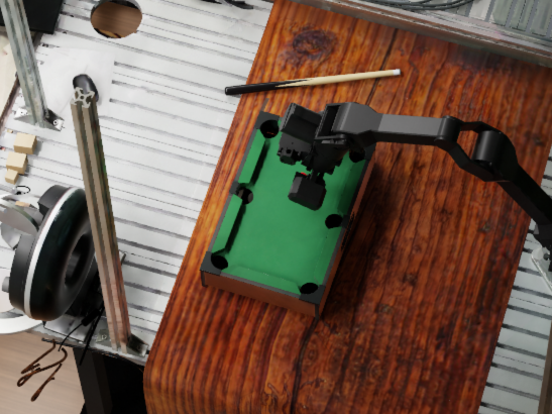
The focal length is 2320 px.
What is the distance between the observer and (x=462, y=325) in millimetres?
4244

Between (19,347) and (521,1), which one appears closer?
(521,1)

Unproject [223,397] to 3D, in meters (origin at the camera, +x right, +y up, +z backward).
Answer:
(-0.095, -0.344, -4.202)

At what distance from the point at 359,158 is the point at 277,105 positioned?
0.678 feet

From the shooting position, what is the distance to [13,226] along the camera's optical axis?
13.541 ft

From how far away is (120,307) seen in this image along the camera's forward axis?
4.060 meters

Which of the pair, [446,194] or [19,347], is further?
[19,347]

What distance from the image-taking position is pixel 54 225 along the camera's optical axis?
4.058 metres

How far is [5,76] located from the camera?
4.517 m

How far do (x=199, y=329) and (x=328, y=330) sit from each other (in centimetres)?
23.6

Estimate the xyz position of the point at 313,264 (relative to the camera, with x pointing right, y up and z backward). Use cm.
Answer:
(6.8, -10.4, -424.3)

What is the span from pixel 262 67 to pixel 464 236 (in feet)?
1.734

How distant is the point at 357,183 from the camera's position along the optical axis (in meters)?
4.301

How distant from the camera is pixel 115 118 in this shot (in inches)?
175.38

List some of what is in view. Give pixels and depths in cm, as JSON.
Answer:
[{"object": "wooden cue stick", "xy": [308, 81], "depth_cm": 446.8}, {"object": "wooden block", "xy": [14, 160], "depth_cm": 438.3}]

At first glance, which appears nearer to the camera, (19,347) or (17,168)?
(17,168)

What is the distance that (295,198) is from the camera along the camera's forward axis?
4177 mm

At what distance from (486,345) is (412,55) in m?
0.625
